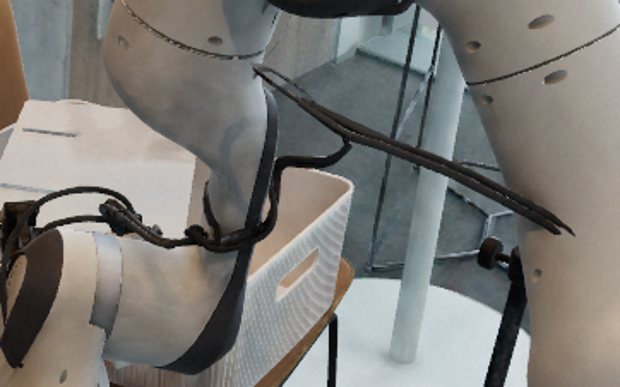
Figure out the depth difference between the surface at (197, 211) and the closer surface at (93, 211)
(Unit: meters)
0.26m
Report the depth value at the surface at (346, 327). (Unit: meters)
2.96m
Is the surface at (7, 283) more than 2.5m from where the picture was taken?
Nope
In this picture, how far from the camera is the surface at (175, 29) in meters?
0.99m
I'd like to know which is nearer the camera: the surface at (518, 190) or the surface at (158, 151).
The surface at (518, 190)
